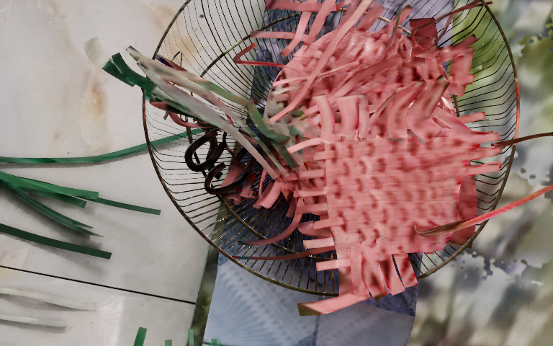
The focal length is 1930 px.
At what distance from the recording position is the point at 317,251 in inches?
89.84

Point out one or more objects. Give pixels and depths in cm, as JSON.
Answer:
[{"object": "white strip", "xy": [53, 300], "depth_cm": 244.4}, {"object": "green strip", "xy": [96, 252], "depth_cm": 246.6}]

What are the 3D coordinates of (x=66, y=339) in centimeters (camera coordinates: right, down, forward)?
(-26.5, 20.9, 242.7)

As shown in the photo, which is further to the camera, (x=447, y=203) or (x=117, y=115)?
(x=117, y=115)

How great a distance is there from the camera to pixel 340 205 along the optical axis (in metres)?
2.250

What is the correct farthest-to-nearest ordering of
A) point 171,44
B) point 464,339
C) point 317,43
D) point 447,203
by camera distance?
point 464,339 > point 171,44 > point 317,43 > point 447,203

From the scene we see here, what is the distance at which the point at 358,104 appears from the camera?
229.7 centimetres

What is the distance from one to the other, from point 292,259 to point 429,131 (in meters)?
0.230

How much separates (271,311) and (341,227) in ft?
0.488

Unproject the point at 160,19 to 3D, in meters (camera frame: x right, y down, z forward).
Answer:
(-0.158, -0.209, 2.629)

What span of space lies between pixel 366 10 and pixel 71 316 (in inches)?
21.09

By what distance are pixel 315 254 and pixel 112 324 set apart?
312mm

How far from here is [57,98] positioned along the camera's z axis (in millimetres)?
2575

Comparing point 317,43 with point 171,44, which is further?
point 171,44

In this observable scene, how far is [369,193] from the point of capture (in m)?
2.255

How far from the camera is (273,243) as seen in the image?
2319mm

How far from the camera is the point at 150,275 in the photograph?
2465 millimetres

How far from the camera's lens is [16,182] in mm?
2504
